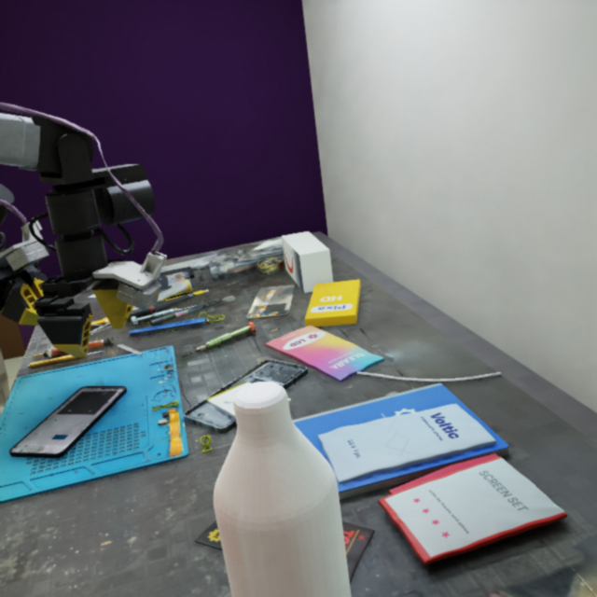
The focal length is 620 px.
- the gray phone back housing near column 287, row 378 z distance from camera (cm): 84
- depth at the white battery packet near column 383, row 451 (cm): 63
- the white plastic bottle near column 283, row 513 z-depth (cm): 35
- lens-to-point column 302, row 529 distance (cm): 35
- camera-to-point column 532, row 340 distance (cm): 81
